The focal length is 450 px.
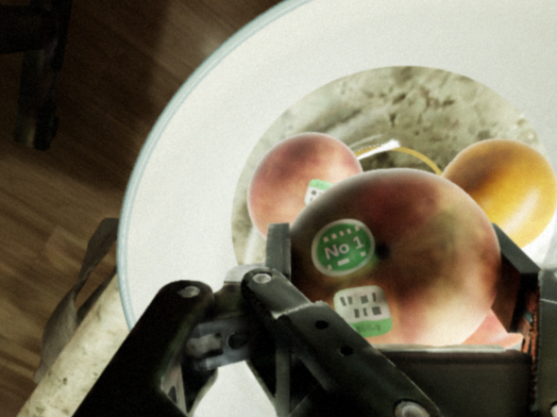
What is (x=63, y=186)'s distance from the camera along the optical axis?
1.310m

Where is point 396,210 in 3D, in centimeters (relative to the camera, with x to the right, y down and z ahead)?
(3.5, 0.1, 13.0)

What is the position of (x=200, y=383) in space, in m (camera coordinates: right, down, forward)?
(-0.020, 0.045, 0.116)

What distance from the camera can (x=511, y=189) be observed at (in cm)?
21.8

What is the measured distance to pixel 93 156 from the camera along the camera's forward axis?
1.270 meters

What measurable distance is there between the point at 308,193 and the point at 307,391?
0.127m

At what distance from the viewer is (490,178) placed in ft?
0.725

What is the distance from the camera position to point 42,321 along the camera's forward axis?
58.94 inches

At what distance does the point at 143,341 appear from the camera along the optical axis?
0.319 ft

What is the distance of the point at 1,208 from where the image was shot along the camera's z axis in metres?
1.349

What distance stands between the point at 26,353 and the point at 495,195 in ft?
5.617

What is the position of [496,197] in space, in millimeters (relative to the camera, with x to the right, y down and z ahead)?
(109, -5, 220)

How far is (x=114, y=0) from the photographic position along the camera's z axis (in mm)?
1114

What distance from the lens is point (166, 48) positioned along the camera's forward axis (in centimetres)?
115.0

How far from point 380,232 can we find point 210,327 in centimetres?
5.4
